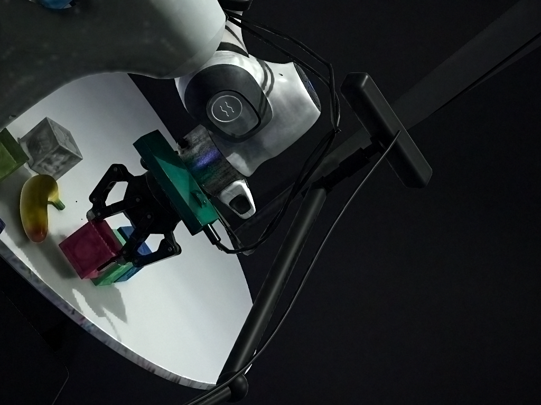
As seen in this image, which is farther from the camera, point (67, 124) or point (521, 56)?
point (521, 56)

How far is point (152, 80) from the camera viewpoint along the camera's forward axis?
3.224m

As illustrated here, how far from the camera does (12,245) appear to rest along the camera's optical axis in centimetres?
216.4

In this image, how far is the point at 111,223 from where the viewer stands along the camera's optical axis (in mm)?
2521

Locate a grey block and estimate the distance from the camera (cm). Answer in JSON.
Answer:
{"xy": [57, 158], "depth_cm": 239.2}

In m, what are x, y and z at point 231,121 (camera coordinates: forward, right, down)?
(2.104, -0.047, -0.096)

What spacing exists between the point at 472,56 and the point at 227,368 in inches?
61.22

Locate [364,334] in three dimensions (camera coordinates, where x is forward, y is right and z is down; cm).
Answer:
(326.6, 17.4, 24.3)

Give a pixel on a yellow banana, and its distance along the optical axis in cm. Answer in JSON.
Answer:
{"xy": [33, 211], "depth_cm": 221.8}

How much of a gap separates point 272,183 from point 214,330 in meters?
0.688

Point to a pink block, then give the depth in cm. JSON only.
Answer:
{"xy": [95, 237], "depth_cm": 221.9}

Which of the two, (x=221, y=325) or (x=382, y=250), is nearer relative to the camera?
(x=221, y=325)

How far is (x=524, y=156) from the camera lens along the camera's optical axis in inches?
123.91

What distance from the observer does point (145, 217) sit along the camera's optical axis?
7.247 feet

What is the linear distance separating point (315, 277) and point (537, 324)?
413mm

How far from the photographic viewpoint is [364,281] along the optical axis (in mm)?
3237

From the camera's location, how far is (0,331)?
1.934 metres

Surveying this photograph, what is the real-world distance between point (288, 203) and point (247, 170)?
177 millimetres

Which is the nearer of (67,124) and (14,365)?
(14,365)

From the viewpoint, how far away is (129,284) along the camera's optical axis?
242.1 cm
